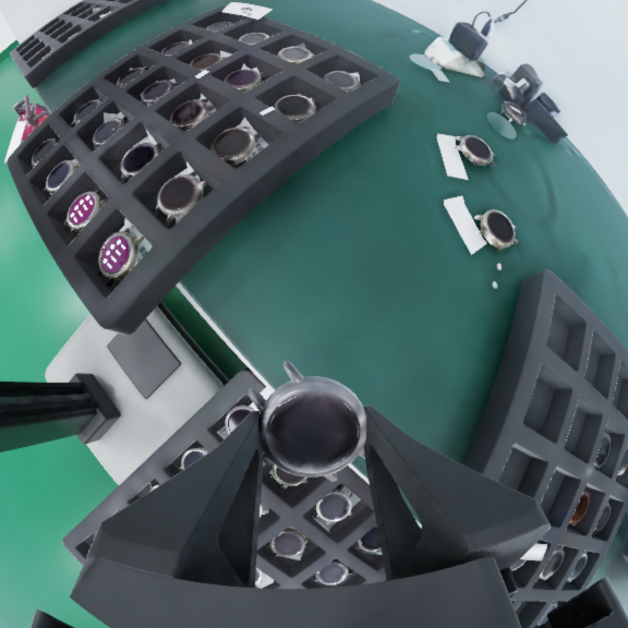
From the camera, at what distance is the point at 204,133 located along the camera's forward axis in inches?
9.10

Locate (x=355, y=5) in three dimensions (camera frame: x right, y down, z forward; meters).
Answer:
(0.074, -0.543, 0.351)

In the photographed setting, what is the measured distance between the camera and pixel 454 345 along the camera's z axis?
0.245 metres

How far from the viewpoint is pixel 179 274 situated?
0.750 feet

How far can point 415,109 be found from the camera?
0.973ft

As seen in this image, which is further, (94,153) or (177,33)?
(177,33)

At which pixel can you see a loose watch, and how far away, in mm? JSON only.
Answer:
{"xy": [472, 145], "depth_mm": 277}

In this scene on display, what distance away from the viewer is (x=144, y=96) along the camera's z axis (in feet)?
0.816

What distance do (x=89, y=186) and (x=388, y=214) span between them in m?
0.292

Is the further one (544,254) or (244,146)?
(544,254)

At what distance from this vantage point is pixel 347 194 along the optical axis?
264 millimetres

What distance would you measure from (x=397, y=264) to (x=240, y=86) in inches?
9.59

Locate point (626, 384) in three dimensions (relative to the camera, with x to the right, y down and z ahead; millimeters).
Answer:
(383, 84, 235)

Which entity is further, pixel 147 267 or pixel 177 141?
pixel 177 141

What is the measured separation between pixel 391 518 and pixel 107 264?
10.14 inches

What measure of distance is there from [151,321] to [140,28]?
0.709 meters

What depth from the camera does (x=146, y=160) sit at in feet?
0.761

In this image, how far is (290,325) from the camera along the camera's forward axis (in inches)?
9.38

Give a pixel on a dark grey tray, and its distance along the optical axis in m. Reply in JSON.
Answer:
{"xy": [146, 9], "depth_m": 0.322}
